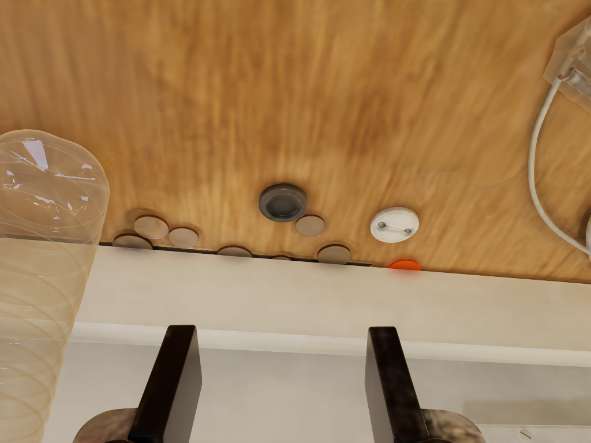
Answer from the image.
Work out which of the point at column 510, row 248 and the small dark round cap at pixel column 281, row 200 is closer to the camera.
The small dark round cap at pixel column 281, row 200 is in front.
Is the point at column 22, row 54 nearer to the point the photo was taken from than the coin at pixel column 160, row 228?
Yep
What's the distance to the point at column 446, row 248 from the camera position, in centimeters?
About 30.9 centimeters.
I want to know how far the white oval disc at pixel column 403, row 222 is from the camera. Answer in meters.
Roughly 0.283 meters.
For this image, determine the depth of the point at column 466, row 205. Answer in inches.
It's 11.0 inches away.
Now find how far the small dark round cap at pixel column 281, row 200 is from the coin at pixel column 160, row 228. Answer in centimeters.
Roughly 7.4 centimeters in a straight line.
